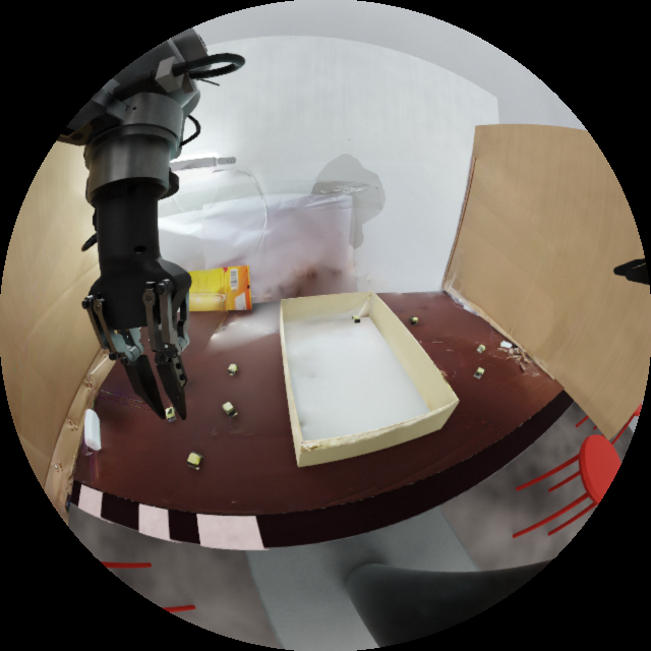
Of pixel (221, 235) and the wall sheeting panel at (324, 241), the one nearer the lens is pixel (221, 235).
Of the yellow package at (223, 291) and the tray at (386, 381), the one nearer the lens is the tray.
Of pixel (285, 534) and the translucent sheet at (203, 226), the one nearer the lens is pixel (285, 534).
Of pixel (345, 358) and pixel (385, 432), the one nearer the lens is pixel (385, 432).
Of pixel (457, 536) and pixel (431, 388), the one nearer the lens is pixel (431, 388).
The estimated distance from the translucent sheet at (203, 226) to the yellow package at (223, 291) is 137 millimetres.
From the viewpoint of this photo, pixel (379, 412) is 237 millimetres away.
